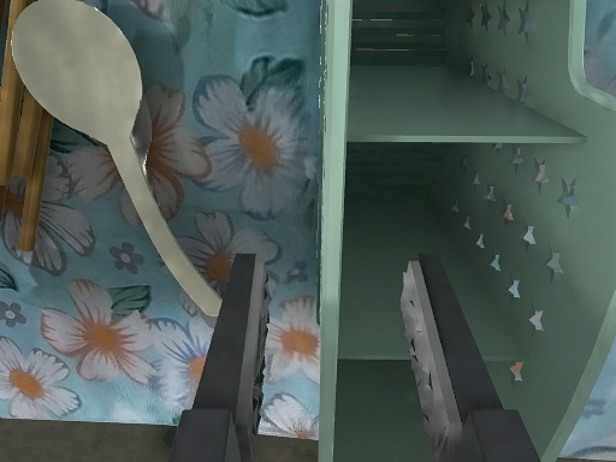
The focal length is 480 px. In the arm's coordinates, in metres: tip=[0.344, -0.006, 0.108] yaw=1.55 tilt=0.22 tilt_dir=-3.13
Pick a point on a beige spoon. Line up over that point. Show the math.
Beige spoon: pixel (61, 41)
Where the gripper would land: (330, 217)
Error right in the picture ~ -0.111 m
Error up in the picture ~ 0.041 m
Picture right, in the arm's axes = (cos(yaw), sin(yaw)) = (cos(1.55), sin(1.55)) = (0.021, 1.000)
Picture up, in the arm's axes = (-sin(yaw), cos(yaw)) = (-1.000, 0.021)
Move = error right * picture right + error up * picture up = -0.111 * (0.021, 1.000) + 0.041 * (-1.000, 0.021) = (-0.043, -0.110) m
New position = tip + move = (0.344, -0.006) + (-0.043, -0.110) = (0.301, -0.116) m
Distance to move = sqrt((-0.043)**2 + (-0.110)**2) = 0.118 m
Lined up already (within 0.02 m)? 0.118 >= 0.02, so no
